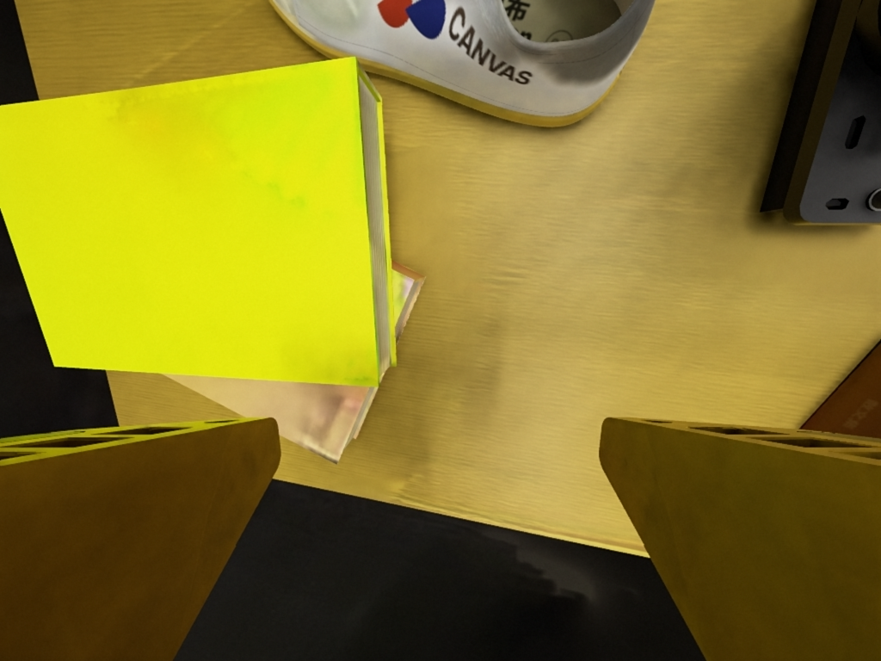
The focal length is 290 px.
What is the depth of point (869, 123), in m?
0.15
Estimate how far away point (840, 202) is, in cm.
16.5
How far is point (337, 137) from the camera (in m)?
0.15
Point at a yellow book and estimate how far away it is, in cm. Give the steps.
Location: (242, 177)
Edges: (186, 80), (203, 376)
Span in the image = √((203 - 186)² + (376 - 80)²) = 296 px
Physical span ≈ 17.5 cm
Distance from the camera = focal length · physical span / span in the image = 290 · 17.5 / 296 = 17.1 cm
